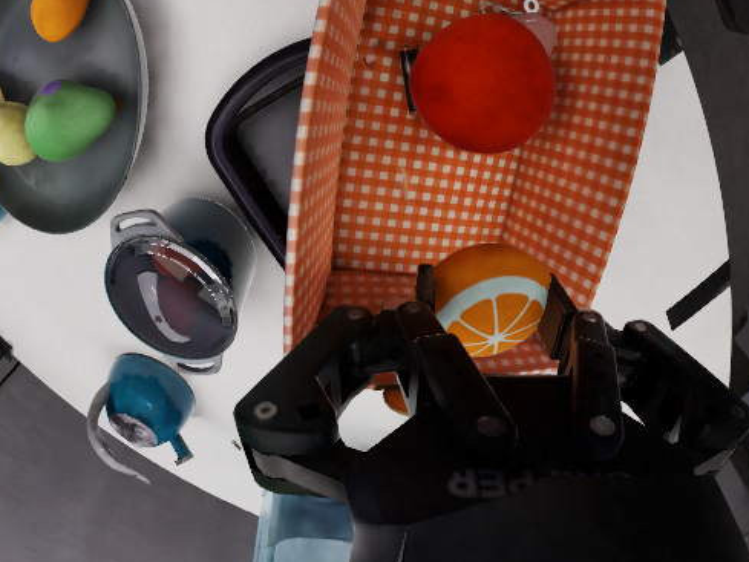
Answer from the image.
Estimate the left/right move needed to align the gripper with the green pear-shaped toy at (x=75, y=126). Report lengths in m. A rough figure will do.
0.28 m left

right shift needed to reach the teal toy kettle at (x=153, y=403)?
No

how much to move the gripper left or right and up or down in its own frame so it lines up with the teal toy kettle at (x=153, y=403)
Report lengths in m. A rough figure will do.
0.32 m left, 0.21 m down

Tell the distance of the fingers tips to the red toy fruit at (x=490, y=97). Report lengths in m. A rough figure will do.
Roughly 0.09 m

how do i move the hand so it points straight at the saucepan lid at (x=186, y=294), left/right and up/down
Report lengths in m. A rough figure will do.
0.19 m left, 0.03 m down

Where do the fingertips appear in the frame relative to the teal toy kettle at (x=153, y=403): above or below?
Above

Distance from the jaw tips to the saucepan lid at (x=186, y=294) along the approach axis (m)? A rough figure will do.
Roughly 0.04 m

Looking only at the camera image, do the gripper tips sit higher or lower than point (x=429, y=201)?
Lower

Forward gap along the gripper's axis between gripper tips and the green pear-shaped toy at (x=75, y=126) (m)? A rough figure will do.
Roughly 0.05 m

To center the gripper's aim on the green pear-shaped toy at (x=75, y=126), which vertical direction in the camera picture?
Up

